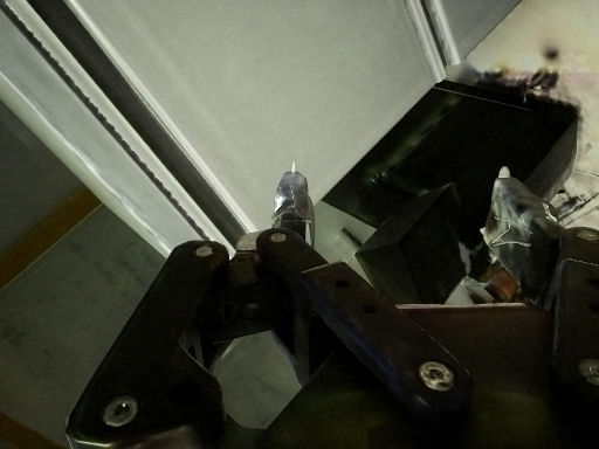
(1) Which object lies further away from the lens, the surface at column 107, row 105 or the black box @ column 413, row 250?
a) the black box @ column 413, row 250
b) the surface at column 107, row 105
Solution: a
(2) What's the depth to the surface at column 147, row 315?
a) 93 millimetres
b) 58 millimetres
Solution: a
(3) Could you estimate how far the surface at column 565, row 153 is from the camera?
a) 10180 millimetres
b) 4827 millimetres
c) 1085 millimetres
d) 2289 millimetres
Solution: c
